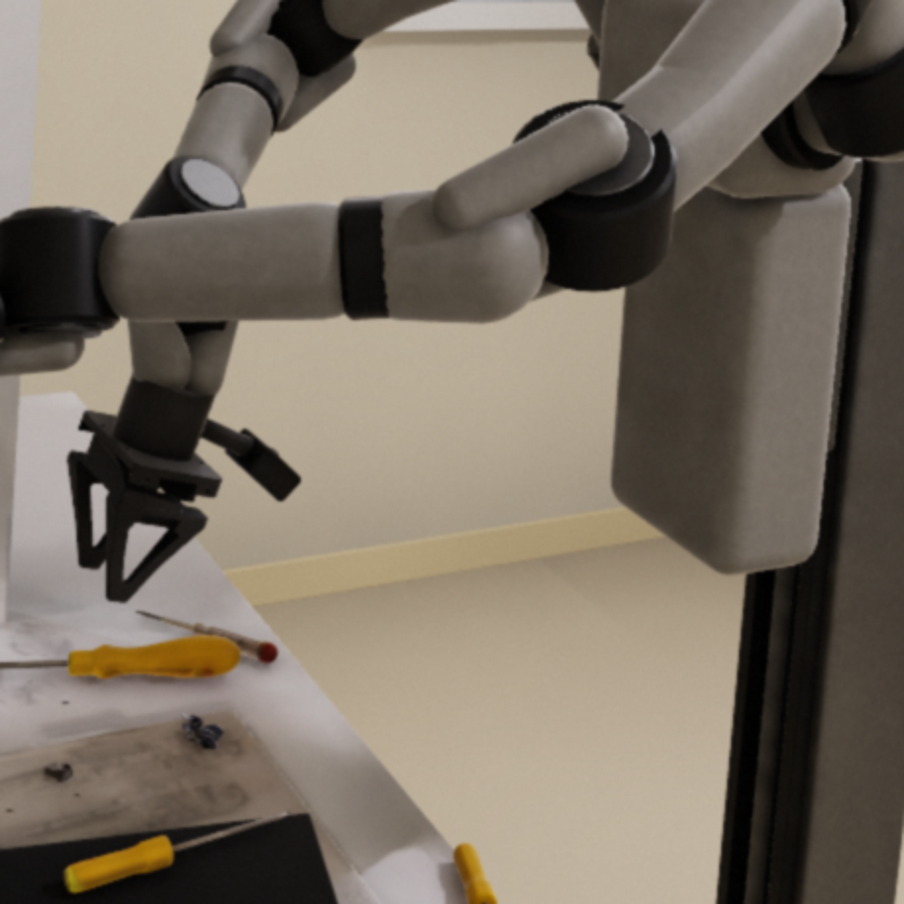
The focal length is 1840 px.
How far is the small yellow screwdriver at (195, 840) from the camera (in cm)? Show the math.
Physical span ≈ 12.4 cm
Opposite edges: (64, 883), (285, 811)
Span in pixels = √((285 − 64)² + (883 − 811)²) = 232 px
Distance = focal length × physical span ÷ span in pixels = 1840 × 12.4 ÷ 232 = 98.3 cm
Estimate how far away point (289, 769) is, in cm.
115.7
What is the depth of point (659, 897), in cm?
229.3
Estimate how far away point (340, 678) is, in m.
2.79
